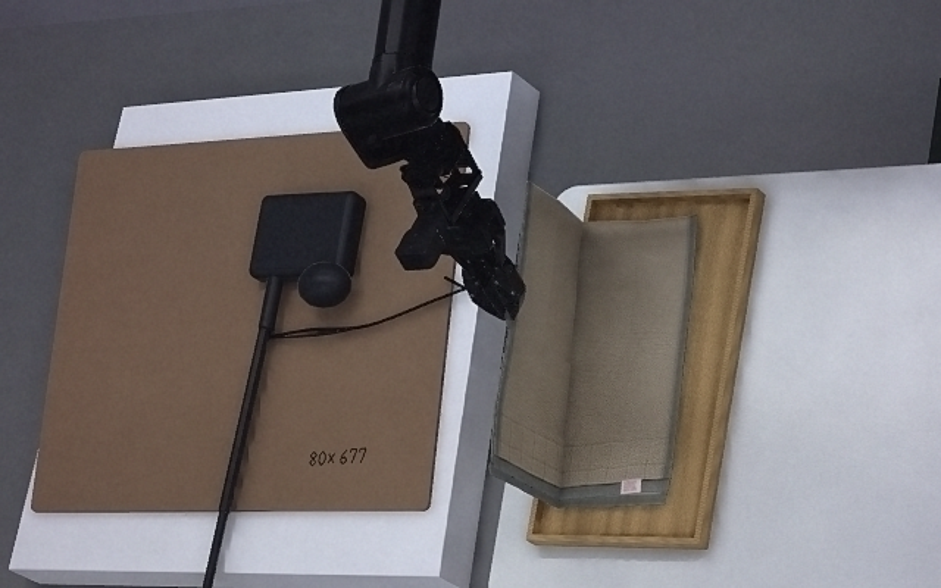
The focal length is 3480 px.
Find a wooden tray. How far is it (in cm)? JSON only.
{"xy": [732, 350], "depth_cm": 452.2}
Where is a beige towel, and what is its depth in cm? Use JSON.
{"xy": [624, 357], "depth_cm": 461.4}
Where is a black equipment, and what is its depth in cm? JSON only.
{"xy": [322, 262], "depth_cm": 575.8}
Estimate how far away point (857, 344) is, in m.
4.449
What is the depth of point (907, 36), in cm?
552.1
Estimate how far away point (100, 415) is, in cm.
598.0
